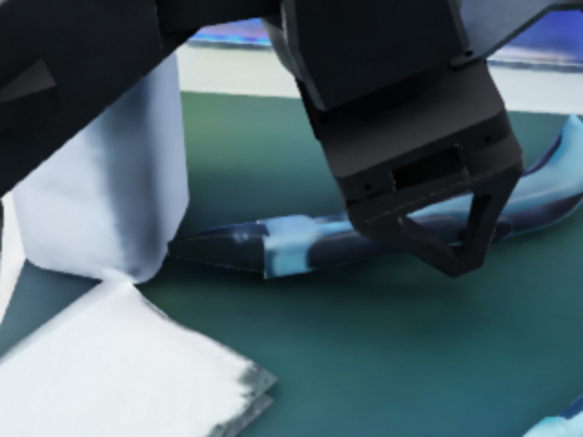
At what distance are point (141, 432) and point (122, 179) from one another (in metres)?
0.097

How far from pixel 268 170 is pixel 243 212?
2.9cm

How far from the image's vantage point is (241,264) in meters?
0.576

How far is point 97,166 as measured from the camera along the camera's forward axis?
1.736 feet

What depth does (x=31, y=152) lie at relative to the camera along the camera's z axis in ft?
1.307

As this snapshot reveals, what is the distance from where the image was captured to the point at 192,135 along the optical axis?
25.44 inches

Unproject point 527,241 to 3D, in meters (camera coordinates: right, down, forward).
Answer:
(0.103, 0.010, 0.596)

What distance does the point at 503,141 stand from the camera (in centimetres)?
50.2

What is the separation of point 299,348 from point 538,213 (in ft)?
0.393

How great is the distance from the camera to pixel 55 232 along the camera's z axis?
1.846 feet

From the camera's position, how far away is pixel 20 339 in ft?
1.830

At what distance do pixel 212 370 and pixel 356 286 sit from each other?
0.076 meters

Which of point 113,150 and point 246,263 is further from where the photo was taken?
point 246,263

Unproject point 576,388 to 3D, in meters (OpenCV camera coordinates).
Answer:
(0.112, 0.067, 0.538)

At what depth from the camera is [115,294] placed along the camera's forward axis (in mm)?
568

